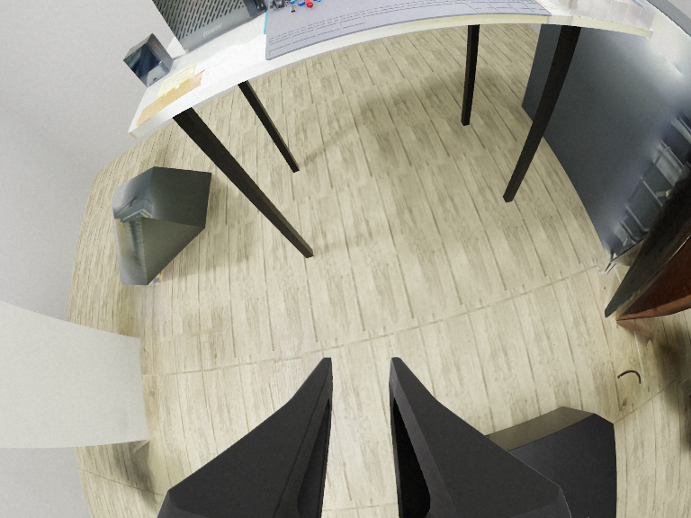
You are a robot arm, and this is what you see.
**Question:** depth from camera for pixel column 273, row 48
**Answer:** 31.7 cm

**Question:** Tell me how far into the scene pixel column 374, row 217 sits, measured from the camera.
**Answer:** 113.5 cm

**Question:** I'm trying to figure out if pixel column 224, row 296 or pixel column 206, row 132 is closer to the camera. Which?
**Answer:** pixel column 206, row 132

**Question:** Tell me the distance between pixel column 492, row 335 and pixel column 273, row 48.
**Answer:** 97.9 cm

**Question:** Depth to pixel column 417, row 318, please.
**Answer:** 97.1 cm

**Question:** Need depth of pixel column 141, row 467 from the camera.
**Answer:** 96.8 cm

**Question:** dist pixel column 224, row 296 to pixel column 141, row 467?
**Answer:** 101.8 cm

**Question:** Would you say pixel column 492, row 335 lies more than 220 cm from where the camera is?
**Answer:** no

